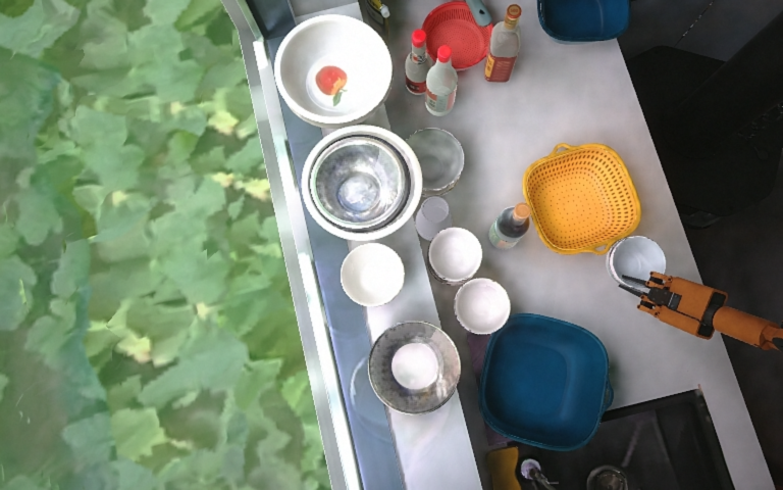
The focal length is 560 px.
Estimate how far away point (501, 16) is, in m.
1.390
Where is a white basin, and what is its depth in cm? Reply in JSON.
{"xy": [330, 64], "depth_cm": 115.4}
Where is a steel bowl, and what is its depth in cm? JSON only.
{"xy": [429, 334], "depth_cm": 105.7}
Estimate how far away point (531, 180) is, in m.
1.274
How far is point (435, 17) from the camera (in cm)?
136.0
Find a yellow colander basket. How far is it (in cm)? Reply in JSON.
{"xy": [589, 185], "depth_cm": 130.0}
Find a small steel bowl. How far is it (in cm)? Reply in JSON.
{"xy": [354, 186], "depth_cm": 111.3}
